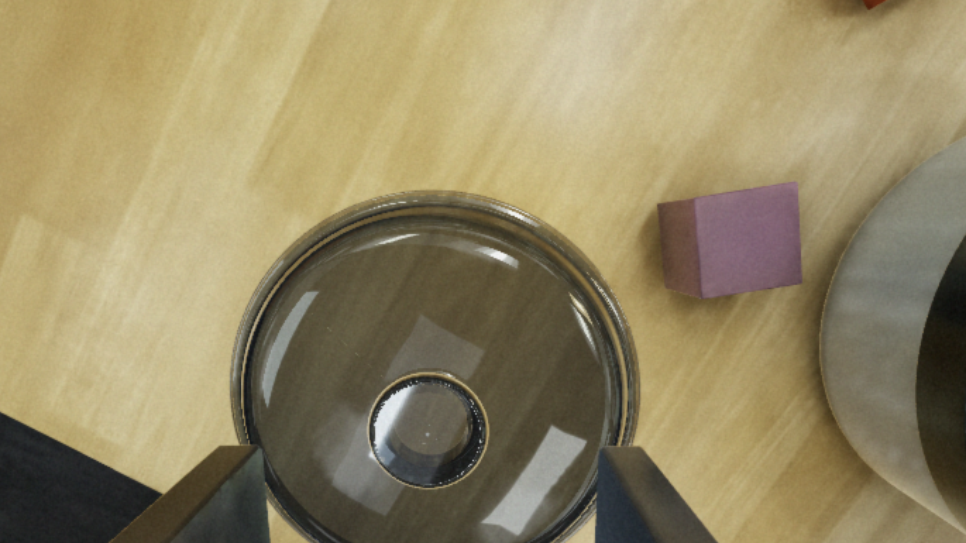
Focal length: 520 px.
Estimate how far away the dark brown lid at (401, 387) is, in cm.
15.3
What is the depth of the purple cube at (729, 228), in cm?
12.9
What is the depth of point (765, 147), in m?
0.150
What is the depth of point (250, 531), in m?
0.085
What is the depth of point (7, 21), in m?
0.147
